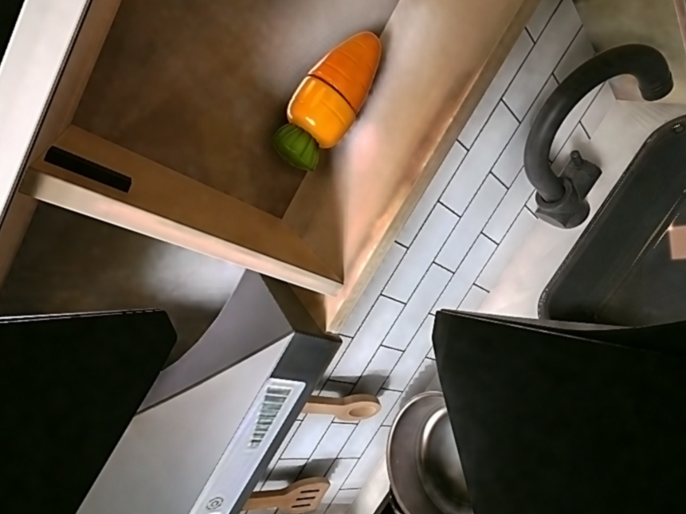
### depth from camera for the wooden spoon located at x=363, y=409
363 mm

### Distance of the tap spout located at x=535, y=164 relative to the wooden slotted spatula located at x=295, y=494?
383 mm

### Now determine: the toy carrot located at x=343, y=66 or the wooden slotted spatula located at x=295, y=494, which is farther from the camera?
the wooden slotted spatula

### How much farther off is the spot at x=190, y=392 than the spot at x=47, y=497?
118 mm

